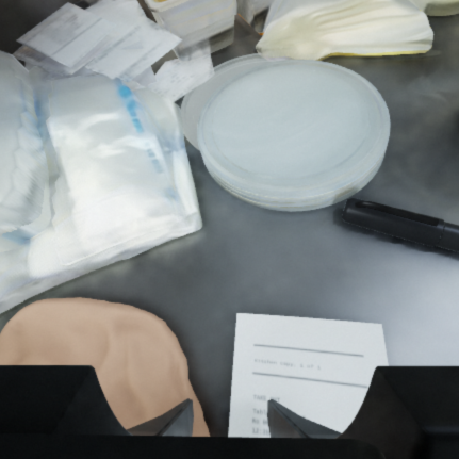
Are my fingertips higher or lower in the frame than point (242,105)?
Lower.
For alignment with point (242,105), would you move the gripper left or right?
right
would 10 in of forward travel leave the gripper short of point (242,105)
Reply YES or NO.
NO.
